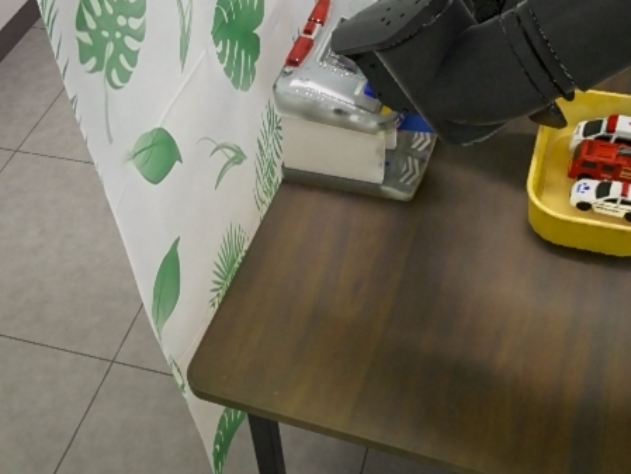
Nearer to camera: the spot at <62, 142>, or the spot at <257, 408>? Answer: The nearer to the camera, of the spot at <62, 142> and the spot at <257, 408>, is the spot at <257, 408>.
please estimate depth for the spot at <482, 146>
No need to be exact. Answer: The photo places the spot at <482, 146> at a depth of 115 centimetres.
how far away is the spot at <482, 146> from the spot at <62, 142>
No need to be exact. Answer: A straight line from the spot at <62, 142> to the spot at <482, 146> would be 155 centimetres long.
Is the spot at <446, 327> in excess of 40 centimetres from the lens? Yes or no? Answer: yes
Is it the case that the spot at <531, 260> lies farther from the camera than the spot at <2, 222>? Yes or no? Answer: no
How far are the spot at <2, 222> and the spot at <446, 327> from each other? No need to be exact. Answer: Measured point to point, the spot at <2, 222> and the spot at <446, 327> are 155 centimetres apart.
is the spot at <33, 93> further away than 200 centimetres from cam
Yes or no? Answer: yes
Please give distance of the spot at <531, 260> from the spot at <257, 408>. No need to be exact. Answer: The distance separating the spot at <531, 260> and the spot at <257, 408> is roughly 38 centimetres.
